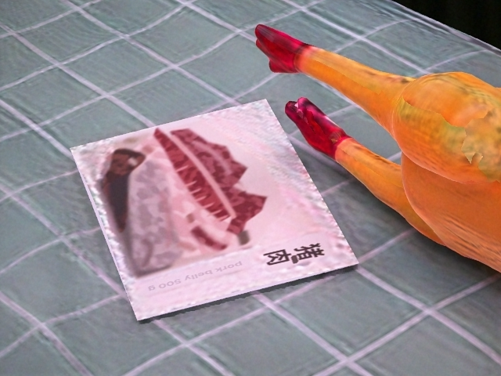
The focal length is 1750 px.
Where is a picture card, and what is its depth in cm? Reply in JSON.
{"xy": [161, 229], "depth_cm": 71.9}
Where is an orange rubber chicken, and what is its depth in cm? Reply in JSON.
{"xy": [459, 173], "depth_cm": 61.9}
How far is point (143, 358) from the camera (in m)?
0.648
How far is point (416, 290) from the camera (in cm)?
66.4
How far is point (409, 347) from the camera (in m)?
0.635
